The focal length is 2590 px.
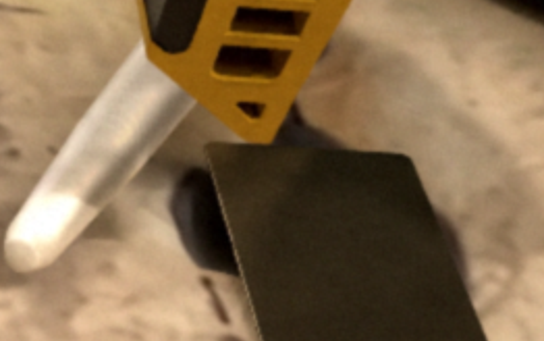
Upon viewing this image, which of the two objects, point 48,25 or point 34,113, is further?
point 48,25

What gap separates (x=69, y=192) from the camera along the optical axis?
1.406ft

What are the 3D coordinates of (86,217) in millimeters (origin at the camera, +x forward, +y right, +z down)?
(431, -31, 8)

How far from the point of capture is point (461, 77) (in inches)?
20.84

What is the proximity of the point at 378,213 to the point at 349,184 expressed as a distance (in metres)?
0.010

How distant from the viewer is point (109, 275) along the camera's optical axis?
436 millimetres

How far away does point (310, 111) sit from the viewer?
509 mm

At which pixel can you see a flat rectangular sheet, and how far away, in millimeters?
(327,271), 445 millimeters

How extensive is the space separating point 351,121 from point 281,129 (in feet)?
0.051

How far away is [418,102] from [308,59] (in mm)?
140

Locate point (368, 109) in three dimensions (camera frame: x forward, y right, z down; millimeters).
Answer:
(513, 19, -12)

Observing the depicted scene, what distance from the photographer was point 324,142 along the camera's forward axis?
0.501 meters

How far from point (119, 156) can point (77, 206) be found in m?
0.019

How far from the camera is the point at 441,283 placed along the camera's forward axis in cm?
44.9

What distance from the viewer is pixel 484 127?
0.511 meters

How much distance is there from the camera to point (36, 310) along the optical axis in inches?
16.64
